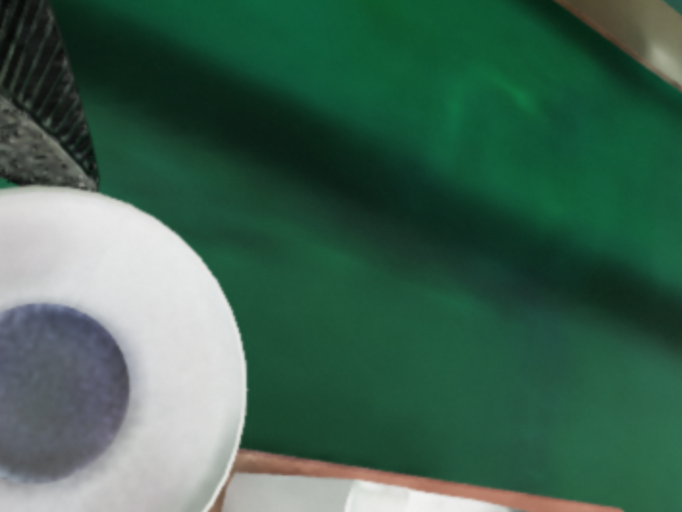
Along the viewing direction, how far away is point (299, 66)? Answer in a sentence.
Answer:
Point (299, 66) sits about 21.8 inches away.
Are the camera and point (160, 255) separated by more than 6 inches? Answer yes or no.
Answer:
Yes
From the camera, how far is point (178, 301)? Tell me briefly.
Answer:
7.7 inches from the camera.
Not the pixel distance, the real one: how far is point (299, 66) from point (160, 255)? Tell me briefly.
Answer:
approx 14.9 inches
